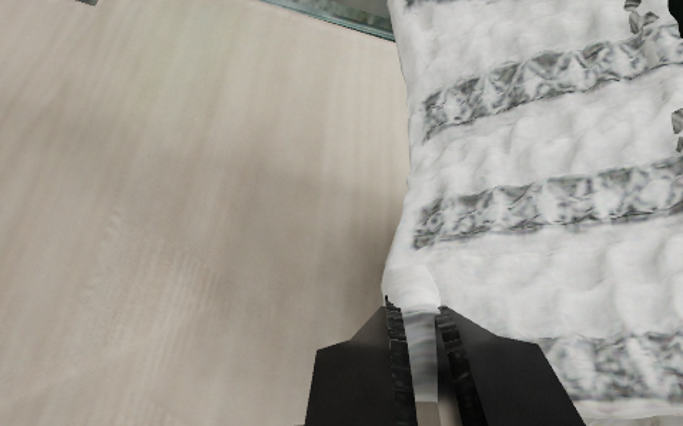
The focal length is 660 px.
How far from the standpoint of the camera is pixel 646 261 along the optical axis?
130 mm

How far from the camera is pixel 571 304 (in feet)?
0.415

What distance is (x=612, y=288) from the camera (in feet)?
0.412

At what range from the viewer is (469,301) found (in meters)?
0.131

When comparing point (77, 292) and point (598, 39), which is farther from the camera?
point (77, 292)

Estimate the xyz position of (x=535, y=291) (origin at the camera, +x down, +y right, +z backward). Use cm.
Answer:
(1.6, 3.8, -13.0)

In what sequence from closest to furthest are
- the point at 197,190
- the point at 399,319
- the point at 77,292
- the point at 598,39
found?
the point at 399,319
the point at 598,39
the point at 77,292
the point at 197,190

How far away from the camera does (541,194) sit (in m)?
0.143

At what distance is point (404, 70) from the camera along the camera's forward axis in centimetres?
17.8

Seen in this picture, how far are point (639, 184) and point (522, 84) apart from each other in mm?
38

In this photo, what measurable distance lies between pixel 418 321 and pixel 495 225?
37mm

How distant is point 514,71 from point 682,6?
1.398 metres

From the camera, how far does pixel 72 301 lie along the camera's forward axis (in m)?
0.247

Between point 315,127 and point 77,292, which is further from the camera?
point 315,127

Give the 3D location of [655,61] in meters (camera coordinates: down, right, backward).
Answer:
(-0.034, 0.071, -0.150)

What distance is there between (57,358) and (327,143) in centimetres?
15.4

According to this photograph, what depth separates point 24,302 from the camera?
24.2 cm

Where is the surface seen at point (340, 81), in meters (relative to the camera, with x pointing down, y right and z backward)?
(-0.068, -0.001, -0.344)

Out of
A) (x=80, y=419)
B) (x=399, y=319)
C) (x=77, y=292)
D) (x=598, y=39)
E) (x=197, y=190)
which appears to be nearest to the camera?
(x=399, y=319)

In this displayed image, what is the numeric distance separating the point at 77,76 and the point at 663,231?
26.0 centimetres

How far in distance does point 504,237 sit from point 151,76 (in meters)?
0.225

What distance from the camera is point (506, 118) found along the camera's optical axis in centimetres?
15.9

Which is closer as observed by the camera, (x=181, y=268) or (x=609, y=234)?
(x=609, y=234)
